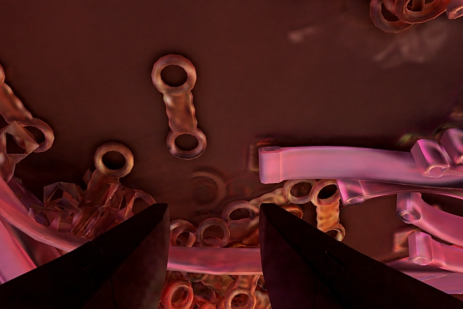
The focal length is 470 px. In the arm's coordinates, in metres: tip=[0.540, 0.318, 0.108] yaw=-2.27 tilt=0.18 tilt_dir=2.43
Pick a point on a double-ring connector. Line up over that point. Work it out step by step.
Double-ring connector: pixel (183, 99)
Spot straight below the gripper: (215, 48)
Gap right in the picture ~ -0.015 m
Gap up in the picture ~ -0.024 m
Picture right, in the arm's axes = (cos(yaw), sin(yaw)) = (cos(-2.27), sin(-2.27)) = (-0.644, -0.765)
Picture up, in the arm's axes = (-sin(yaw), cos(yaw)) = (0.765, -0.644)
Move = gap right * picture right + gap up * picture up = -0.015 * (-0.644, -0.765) + (-0.024) * (0.765, -0.644) = (-0.009, 0.027) m
Target = tip + move = (0.540, 0.318) + (-0.009, 0.027) = (0.531, 0.345) m
Length of the move = sqrt((-0.009)**2 + 0.027**2) = 0.028 m
Lined up already (within 0.02 m)? 0.028 >= 0.02, so no
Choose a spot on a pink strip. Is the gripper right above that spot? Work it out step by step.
Pink strip: pixel (393, 166)
Spot straight below the gripper: (215, 48)
Gap right in the picture ~ 0.093 m
Gap up in the picture ~ -0.061 m
Picture right, in the arm's axes = (cos(yaw), sin(yaw)) = (cos(-2.27), sin(-2.27)) = (-0.644, -0.765)
Picture up, in the arm's axes = (-sin(yaw), cos(yaw)) = (0.765, -0.644)
Move = gap right * picture right + gap up * picture up = 0.093 * (-0.644, -0.765) + (-0.061) * (0.765, -0.644) = (-0.107, -0.032) m
Target = tip + move = (0.540, 0.318) + (-0.107, -0.032) = (0.433, 0.286) m
Length of the move = sqrt((-0.107)**2 + (-0.032)**2) = 0.112 m
Lined up (within 0.02 m)? 0.112 >= 0.02, so no
